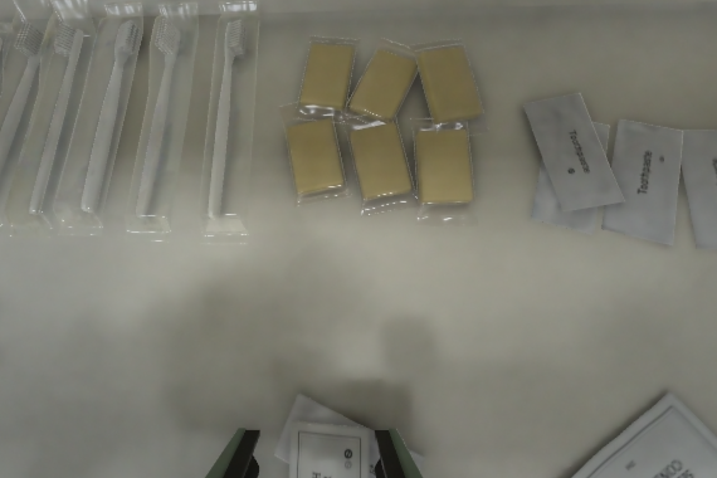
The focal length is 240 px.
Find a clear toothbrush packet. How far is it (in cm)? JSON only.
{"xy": [228, 203], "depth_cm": 17.0}
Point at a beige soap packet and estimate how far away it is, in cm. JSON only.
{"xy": [440, 205], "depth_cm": 16.4}
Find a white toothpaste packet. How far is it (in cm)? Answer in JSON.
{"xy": [545, 195], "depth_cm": 16.7}
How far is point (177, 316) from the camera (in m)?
0.17
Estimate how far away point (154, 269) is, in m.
0.18
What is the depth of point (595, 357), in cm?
14.8
